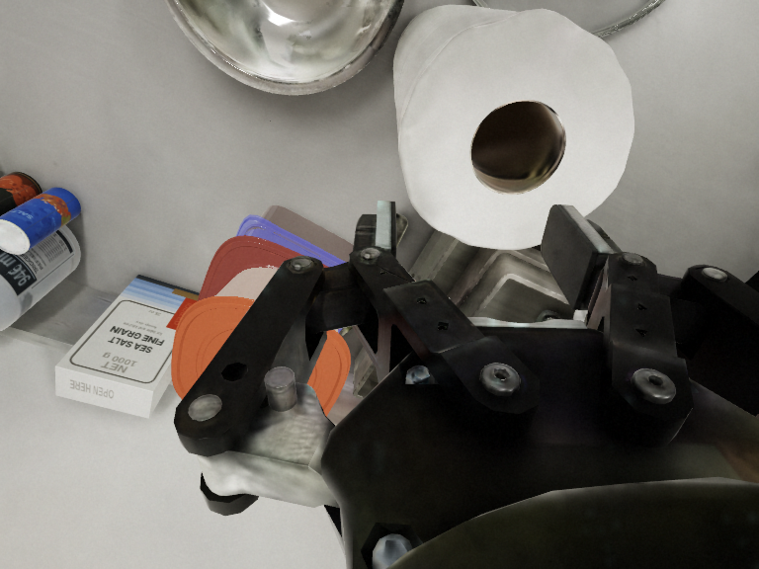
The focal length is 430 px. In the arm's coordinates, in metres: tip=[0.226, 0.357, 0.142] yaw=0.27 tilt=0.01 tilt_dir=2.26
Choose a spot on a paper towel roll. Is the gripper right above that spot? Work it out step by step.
Paper towel roll: at (480, 85)
Where the gripper would land: (453, 181)
Gap right in the image ≈ 0.006 m
Gap up in the image ≈ 0.042 m
Image right, in the arm's axes = (cos(yaw), sin(yaw)) = (cos(0.27), sin(0.27)) = (0.964, 0.267)
Image up, in the arm's axes = (-sin(yaw), cos(yaw)) = (-0.267, 0.964)
Move = gap right × image right + gap up × image up = 0.006 × (0.964, 0.267) + 0.042 × (-0.267, 0.964) = (-0.005, 0.042) m
Goal = tip + move = (0.226, 0.357) + (-0.005, 0.042) = (0.221, 0.399) m
Length of the move = √((-0.005)² + 0.042²) = 0.042 m
Lined up (within 0.02 m)? 0.042 ≥ 0.02, so no
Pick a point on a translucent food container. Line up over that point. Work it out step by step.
Translucent food container: at (282, 218)
Where the gripper would land: (453, 181)
Gap right in the image ≈ -0.145 m
Gap up in the image ≈ -0.138 m
Image right, in the arm's axes = (cos(yaw), sin(yaw)) = (cos(0.27), sin(0.27)) = (0.964, 0.267)
Image up, in the arm's axes = (-sin(yaw), cos(yaw)) = (-0.267, 0.964)
Move = gap right × image right + gap up × image up = -0.145 × (0.964, 0.267) + (-0.138) × (-0.267, 0.964) = (-0.103, -0.172) m
Goal = tip + move = (0.226, 0.357) + (-0.103, -0.172) = (0.123, 0.185) m
Length of the move = √((-0.103)² + (-0.172)²) = 0.200 m
Lined up already (within 0.02 m)? 0.200 ≥ 0.02, so no
